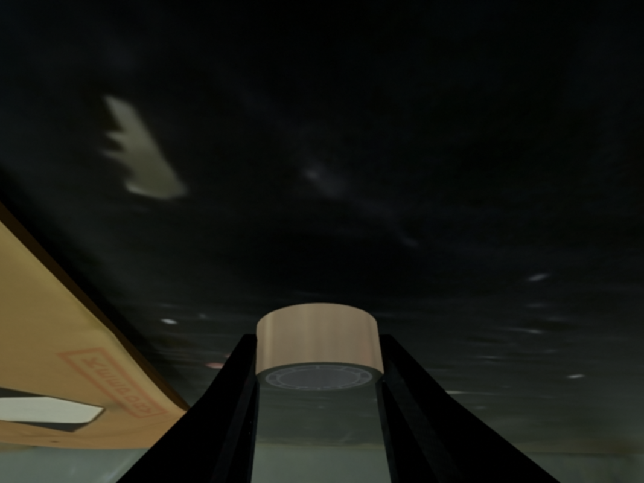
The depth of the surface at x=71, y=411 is 264 millimetres.
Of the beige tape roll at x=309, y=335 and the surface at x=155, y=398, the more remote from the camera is the surface at x=155, y=398.
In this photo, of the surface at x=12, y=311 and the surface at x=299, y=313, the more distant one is the surface at x=12, y=311.
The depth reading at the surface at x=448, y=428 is 68 millimetres.
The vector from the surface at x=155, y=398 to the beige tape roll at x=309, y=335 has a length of 256 millimetres.
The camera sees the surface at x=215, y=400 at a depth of 72 millimetres.
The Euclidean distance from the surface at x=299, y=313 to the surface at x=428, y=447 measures 45 millimetres.
